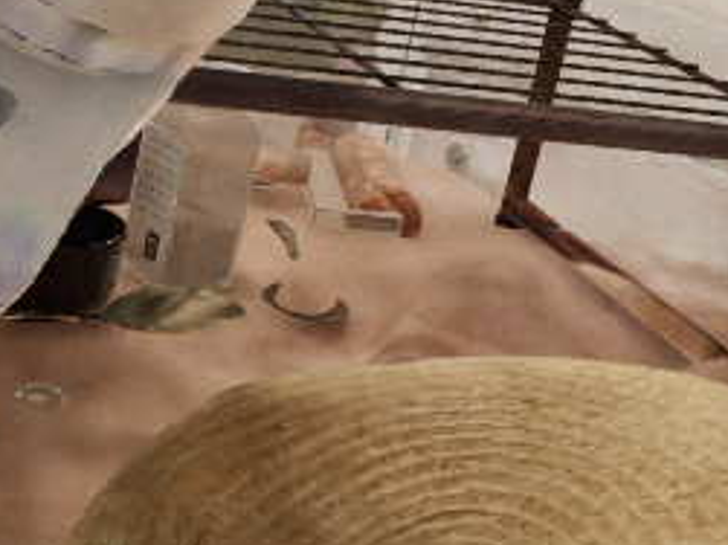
Q: What distance is the surface at column 233, row 523 from the camera at? Roughly is fine.
A: Approximately 34 cm.
Q: Q: distance between the surface at column 549, row 430 and the surface at column 120, row 230? Roughly is fine.
A: Approximately 41 cm.
Q: Please tell me the depth of the surface at column 300, row 276 as seen from the camera. Roughly is fine.
A: Approximately 83 cm.
Q: How far away does the surface at column 120, row 230 sit from the point where this was shot? Roughly is fine.
A: Approximately 74 cm.
Q: Check whether the distance from the camera to the surface at column 549, row 430 exceeds 20 cm. Yes or no?
A: Yes.
Q: Straight-line distance, the surface at column 233, row 523 to the surface at column 21, row 143? Roughly is fine.
A: Approximately 9 cm.
Q: Quick one: depth of the surface at column 511, row 210? Roughly is fine.
A: Approximately 98 cm.
Q: What depth would a depth sensor at the camera report for the surface at column 567, row 407? Roughly is fine.
A: Approximately 37 cm.
